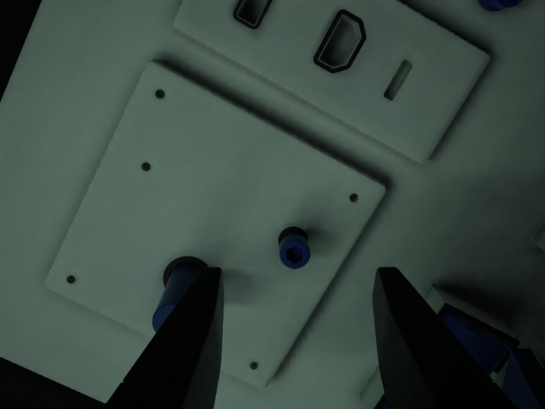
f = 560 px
> The surface at 179,82 — depth?
The surface at 179,82 sits 22.5 centimeters from the camera.
> Compare the depth of the surface at 471,38 and the surface at 529,375. Which is farther?
Of the two, the surface at 471,38 and the surface at 529,375, the farther is the surface at 471,38.
> How far back from the lens is the surface at 35,167?
In camera coordinates, the surface at 35,167 has a depth of 24.2 centimeters.
> Where along the depth axis is the surface at 306,395, counting from the camera?
Seen from the camera, the surface at 306,395 lies at a depth of 27.3 centimeters.
> What depth does the camera see the surface at 79,94 at?
In camera coordinates, the surface at 79,94 has a depth of 23.4 centimeters.
> please estimate depth for the surface at 521,61
The estimated depth of the surface at 521,61 from the camera is 23.2 centimeters.
> how far is it the surface at 471,38 to the surface at 79,94
The real-world distance between the surface at 471,38 and the surface at 79,94 is approximately 16.3 centimeters.
